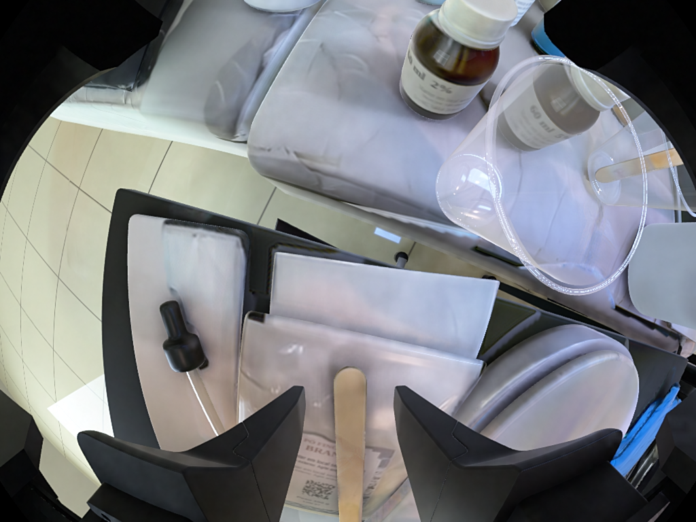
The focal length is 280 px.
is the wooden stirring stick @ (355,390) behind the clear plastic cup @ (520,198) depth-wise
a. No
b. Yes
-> a. No
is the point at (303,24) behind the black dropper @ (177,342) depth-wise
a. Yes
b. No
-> a. Yes
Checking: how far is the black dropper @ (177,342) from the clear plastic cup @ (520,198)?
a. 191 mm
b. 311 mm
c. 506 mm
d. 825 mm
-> a. 191 mm
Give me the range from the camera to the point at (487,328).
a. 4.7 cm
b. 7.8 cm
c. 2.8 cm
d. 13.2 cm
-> d. 13.2 cm
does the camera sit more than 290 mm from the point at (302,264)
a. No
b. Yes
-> a. No
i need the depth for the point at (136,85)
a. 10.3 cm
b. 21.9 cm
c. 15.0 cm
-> c. 15.0 cm
